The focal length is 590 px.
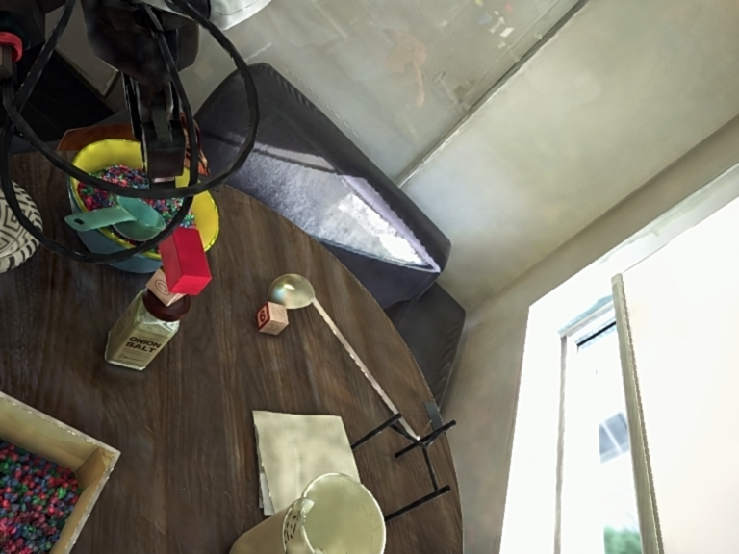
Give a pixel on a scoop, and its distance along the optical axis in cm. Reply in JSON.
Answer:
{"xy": [137, 214], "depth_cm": 70.7}

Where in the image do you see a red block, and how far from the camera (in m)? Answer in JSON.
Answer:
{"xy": [192, 260], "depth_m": 0.539}

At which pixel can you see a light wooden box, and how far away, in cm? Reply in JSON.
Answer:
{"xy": [58, 440], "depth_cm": 49.3}

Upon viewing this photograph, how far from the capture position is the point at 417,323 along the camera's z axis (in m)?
1.894

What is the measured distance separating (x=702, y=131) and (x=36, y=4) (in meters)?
1.951

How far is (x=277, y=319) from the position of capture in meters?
0.768

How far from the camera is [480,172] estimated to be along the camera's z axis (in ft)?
6.850

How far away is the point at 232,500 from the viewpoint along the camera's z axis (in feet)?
2.005

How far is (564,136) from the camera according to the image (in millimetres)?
1948

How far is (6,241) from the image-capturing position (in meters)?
0.603

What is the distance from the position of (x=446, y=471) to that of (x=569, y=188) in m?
1.428

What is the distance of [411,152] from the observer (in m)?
2.128

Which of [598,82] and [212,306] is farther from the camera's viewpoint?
[598,82]

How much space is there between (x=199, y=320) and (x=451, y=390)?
131.3 cm

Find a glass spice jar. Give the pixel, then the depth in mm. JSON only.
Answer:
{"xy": [132, 334], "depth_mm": 578}

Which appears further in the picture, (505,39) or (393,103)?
(393,103)

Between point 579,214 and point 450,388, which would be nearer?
point 450,388

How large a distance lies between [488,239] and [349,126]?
2.172 feet

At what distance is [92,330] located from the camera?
24.45 inches

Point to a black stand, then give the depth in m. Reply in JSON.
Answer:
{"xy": [446, 427], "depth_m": 0.750}

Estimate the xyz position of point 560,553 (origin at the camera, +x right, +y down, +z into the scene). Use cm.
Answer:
(39.5, 57.1, 121.1)

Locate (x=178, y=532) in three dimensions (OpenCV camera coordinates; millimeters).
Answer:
(-181, 243, 557)
